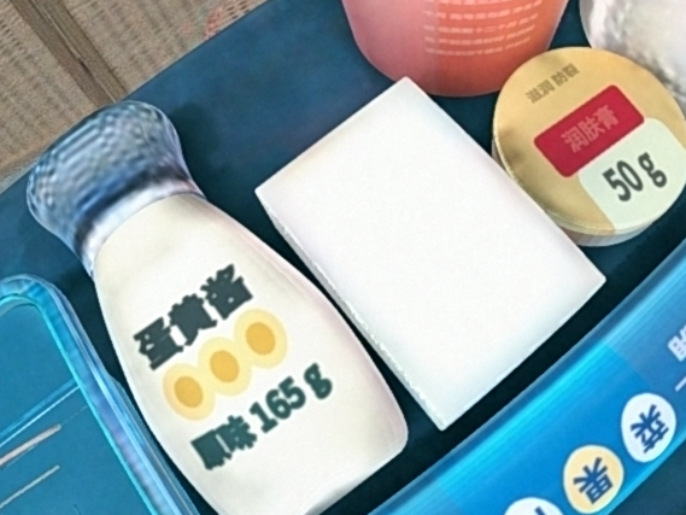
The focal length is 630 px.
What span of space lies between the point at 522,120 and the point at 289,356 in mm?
113

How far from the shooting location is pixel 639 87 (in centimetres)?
20.7

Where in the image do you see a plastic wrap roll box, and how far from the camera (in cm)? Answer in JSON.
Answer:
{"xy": [551, 427], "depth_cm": 15.5}

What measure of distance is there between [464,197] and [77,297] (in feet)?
0.492

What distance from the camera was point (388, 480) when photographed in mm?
197

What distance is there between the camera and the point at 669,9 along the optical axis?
0.635ft

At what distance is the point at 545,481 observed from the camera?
0.487ft

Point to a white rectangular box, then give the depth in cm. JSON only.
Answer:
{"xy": [404, 173], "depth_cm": 19.4}

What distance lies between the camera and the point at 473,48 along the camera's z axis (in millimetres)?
203

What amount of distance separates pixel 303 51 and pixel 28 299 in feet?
0.499

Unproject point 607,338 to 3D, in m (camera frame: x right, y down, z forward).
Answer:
(0.074, 0.023, 0.167)

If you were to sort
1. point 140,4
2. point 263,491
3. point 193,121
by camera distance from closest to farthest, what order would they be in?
point 263,491, point 193,121, point 140,4

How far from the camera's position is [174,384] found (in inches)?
6.64

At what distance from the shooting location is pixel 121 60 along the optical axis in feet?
3.194

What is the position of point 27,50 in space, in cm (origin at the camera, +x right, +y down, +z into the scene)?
(-48.6, -32.2, 85.6)

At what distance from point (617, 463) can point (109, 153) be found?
0.176 metres

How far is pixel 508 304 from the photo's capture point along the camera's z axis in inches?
6.96

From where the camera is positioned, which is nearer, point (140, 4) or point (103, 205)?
point (103, 205)

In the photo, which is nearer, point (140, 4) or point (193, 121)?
point (193, 121)

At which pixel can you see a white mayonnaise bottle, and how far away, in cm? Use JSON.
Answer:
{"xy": [253, 429], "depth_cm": 16.2}
